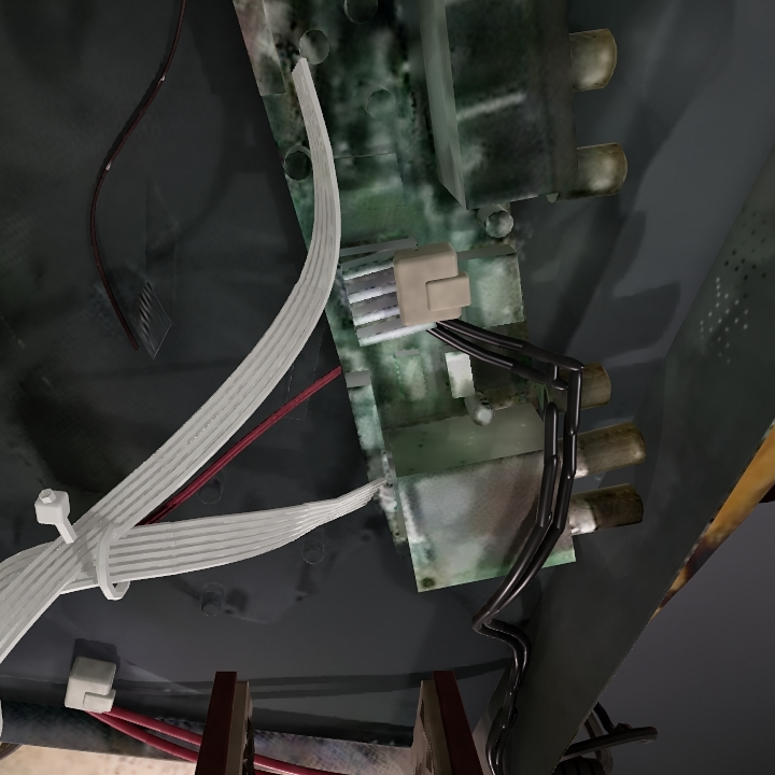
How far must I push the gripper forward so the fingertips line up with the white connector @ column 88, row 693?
0.051 meters
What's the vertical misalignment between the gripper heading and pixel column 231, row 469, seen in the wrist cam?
Up by 0.009 meters
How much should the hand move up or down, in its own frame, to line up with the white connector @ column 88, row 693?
Down by 0.068 meters
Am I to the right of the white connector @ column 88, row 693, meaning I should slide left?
Yes
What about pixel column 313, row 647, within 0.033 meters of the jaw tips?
No
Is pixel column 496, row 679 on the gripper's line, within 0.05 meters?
No
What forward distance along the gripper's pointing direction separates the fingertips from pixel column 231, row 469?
0.061 meters
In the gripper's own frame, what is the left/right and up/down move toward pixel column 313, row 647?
Left by 0.003 meters and down by 0.058 meters
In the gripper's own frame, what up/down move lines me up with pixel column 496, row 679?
Down by 0.072 meters
